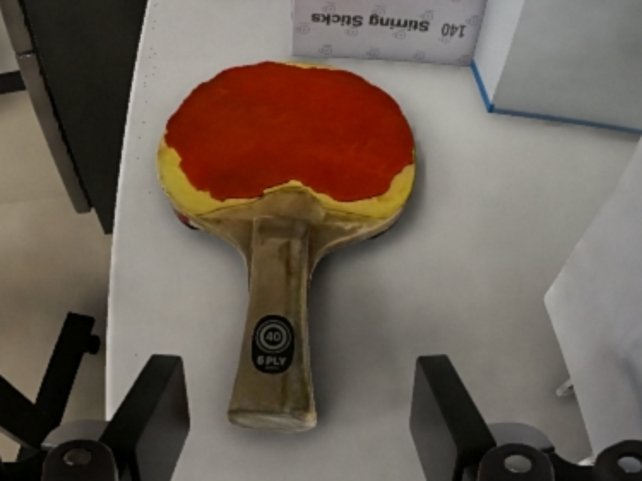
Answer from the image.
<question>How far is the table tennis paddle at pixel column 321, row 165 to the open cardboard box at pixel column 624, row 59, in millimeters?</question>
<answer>217 millimeters</answer>
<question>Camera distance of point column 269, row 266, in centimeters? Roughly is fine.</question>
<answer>I'd estimate 21 centimeters.</answer>
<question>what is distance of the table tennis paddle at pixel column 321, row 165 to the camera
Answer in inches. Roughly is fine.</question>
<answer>Around 10 inches.</answer>
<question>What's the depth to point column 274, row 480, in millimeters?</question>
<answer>About 177 millimeters.</answer>
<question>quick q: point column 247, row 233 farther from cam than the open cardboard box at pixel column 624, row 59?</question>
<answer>No</answer>
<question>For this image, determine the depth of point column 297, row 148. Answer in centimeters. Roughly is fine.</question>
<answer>Close to 27 centimeters.</answer>
